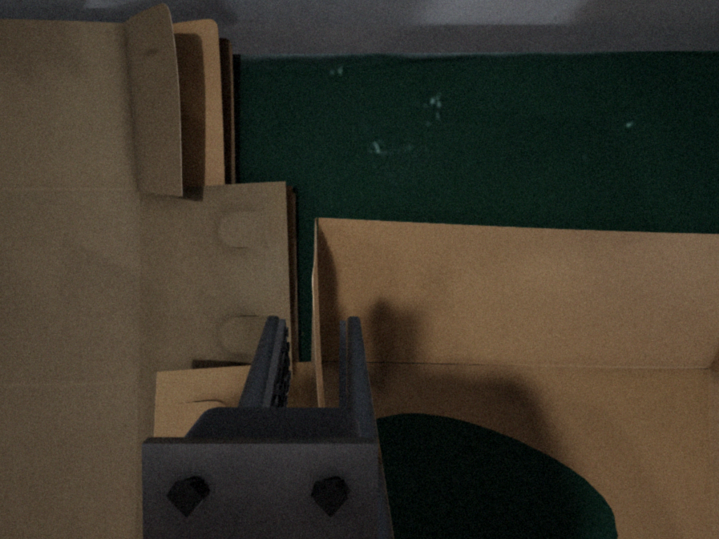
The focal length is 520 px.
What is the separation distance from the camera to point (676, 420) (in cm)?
31.7

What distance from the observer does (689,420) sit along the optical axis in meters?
0.318

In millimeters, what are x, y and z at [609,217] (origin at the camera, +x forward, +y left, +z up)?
(323, -152, 32)

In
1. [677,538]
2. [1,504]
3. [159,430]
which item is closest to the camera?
[159,430]

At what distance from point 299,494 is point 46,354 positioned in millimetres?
280

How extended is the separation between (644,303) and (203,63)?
27.3 cm

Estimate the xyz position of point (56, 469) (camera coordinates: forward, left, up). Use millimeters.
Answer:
(281, 165, -109)

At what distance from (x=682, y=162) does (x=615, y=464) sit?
7.39 inches

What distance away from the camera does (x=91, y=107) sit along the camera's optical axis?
0.915ft

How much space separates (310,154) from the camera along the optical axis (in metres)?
0.309

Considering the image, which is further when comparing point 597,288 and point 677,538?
point 677,538

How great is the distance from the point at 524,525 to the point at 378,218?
196mm

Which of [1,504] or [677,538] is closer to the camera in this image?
[1,504]

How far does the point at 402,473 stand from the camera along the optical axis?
0.301 m

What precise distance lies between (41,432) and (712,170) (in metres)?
0.424

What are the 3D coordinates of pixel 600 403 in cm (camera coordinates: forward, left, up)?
(31.3, -14.1, -7.8)

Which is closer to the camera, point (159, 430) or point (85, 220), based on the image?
point (159, 430)

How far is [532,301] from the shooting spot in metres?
0.285

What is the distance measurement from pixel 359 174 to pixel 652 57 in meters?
0.201

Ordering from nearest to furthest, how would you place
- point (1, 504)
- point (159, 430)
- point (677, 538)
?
point (159, 430)
point (1, 504)
point (677, 538)

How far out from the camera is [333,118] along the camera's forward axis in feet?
1.021

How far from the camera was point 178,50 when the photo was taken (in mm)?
280

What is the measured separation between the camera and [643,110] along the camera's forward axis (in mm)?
329
